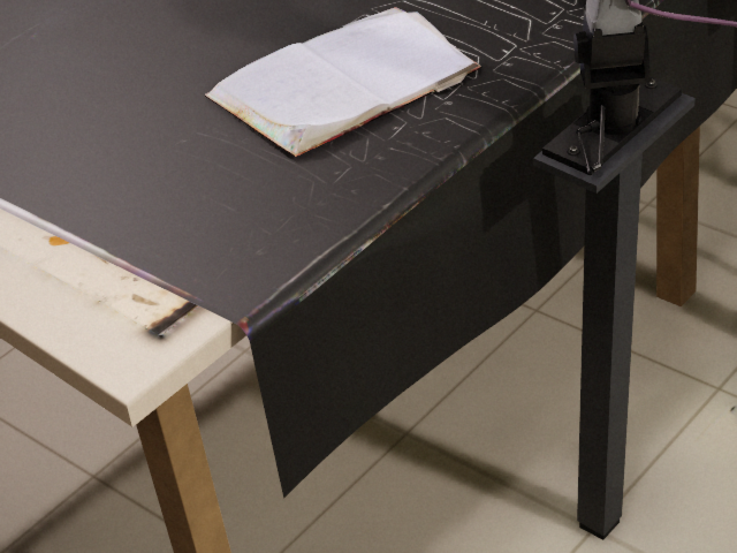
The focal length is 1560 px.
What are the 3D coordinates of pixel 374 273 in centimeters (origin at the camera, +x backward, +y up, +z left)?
(-195.9, 0.4, -0.8)

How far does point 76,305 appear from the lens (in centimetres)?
186.6

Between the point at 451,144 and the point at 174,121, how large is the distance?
0.385 metres

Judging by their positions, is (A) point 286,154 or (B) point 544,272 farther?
(B) point 544,272

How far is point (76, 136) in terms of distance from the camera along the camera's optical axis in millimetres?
2116

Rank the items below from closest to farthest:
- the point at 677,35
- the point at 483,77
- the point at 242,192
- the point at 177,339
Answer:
the point at 177,339 < the point at 242,192 < the point at 483,77 < the point at 677,35

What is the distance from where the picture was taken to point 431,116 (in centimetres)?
209.0

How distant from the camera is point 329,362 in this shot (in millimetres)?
1961

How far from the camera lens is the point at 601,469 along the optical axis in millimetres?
2416

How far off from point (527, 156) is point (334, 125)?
10.73 inches

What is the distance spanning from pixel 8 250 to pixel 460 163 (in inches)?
23.08

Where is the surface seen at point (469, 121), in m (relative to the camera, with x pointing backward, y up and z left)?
(-2.076, 0.206, -0.134)

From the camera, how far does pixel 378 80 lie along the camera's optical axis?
7.023 feet

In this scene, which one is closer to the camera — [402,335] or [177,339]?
[177,339]

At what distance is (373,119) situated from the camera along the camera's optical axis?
6.842 feet

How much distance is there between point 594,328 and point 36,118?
2.757 feet

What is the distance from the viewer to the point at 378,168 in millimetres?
2016
